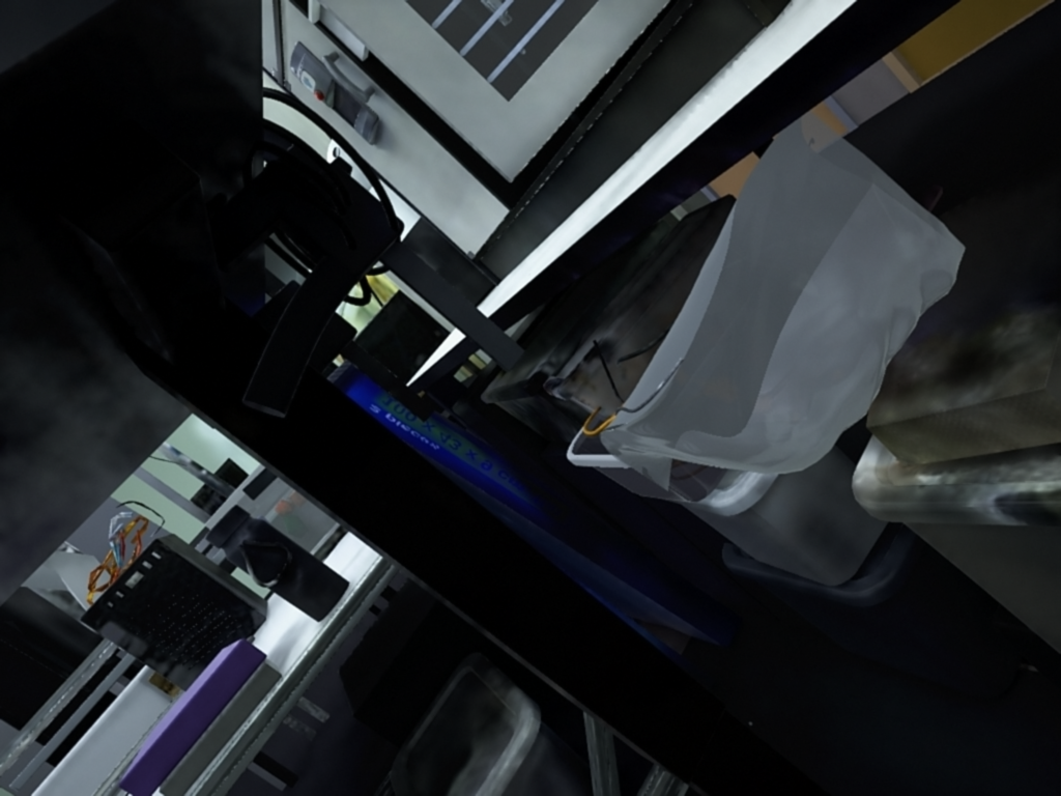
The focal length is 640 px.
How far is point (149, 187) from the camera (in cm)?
25.0
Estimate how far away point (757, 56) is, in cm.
49.5
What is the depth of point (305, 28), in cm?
108.5
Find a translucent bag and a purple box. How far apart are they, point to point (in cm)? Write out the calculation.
Translucent bag: at (796, 250), depth ~ 41.3 cm
Purple box: at (197, 715), depth ~ 98.5 cm
Offset in the image plane ~ 90.2 cm
Depth offset = 98.5 - 41.3 = 57.2 cm
Distance = sqrt(offset in the image plane**2 + depth offset**2) = sqrt(90.2**2 + 57.2**2) = 106.8 cm
